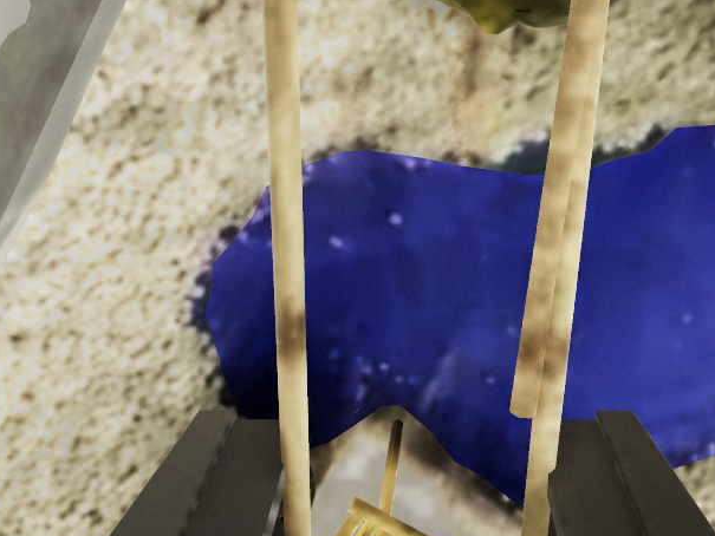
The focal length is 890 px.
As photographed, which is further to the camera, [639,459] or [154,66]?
[154,66]

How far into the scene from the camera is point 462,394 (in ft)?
0.727

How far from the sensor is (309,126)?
194 mm

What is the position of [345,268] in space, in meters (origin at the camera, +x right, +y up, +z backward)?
(-0.003, 0.000, -0.213)

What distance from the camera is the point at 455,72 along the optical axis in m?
0.185

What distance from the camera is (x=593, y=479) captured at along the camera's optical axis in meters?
0.094

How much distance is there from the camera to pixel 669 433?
8.56 inches

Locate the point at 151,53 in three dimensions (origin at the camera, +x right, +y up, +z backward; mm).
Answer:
(-42, 44, -182)

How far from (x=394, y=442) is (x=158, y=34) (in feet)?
0.340

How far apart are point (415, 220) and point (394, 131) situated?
0.022 m

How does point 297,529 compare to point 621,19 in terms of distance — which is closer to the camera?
point 297,529

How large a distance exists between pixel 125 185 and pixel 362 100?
0.182ft

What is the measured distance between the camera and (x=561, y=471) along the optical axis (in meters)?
0.096

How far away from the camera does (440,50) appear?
0.596 ft

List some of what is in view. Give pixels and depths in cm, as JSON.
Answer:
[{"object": "tan stick", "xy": [545, 351], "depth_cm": 8.9}]

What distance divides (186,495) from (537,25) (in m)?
0.110

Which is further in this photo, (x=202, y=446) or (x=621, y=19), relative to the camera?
(x=621, y=19)

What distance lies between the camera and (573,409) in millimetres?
219
